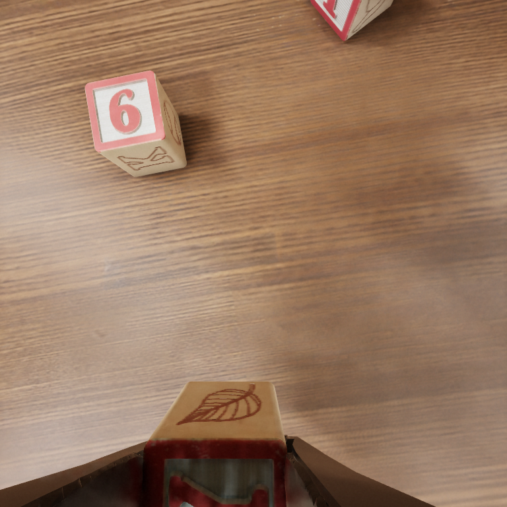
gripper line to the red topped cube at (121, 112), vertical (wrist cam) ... 4.7 inches up.
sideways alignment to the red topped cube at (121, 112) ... 1.8 inches to the left.
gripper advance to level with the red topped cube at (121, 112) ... 0.7 inches.
